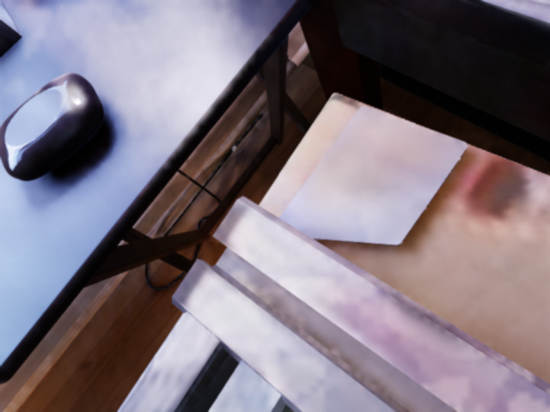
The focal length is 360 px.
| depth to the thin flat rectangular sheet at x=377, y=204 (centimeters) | 14.1 |
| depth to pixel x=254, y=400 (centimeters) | 9.4 |
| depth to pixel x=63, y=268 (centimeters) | 26.4 |
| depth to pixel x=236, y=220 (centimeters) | 11.1 |
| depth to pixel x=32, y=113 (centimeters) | 27.6 |
